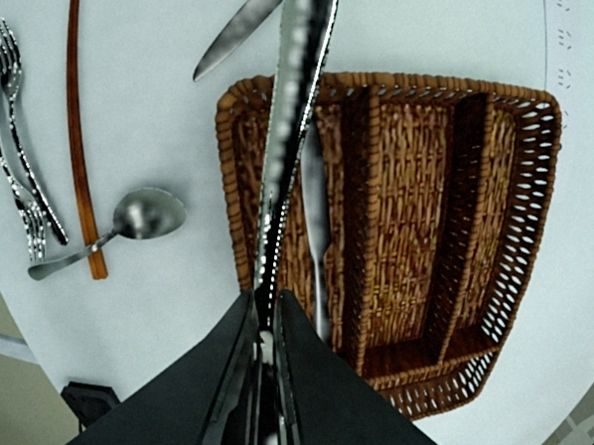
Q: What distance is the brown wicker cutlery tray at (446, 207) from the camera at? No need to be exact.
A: 24 cm
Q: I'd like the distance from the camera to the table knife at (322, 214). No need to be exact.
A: 23 cm
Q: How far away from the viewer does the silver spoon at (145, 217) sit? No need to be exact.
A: 22 cm
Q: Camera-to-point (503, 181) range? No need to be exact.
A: 23 cm
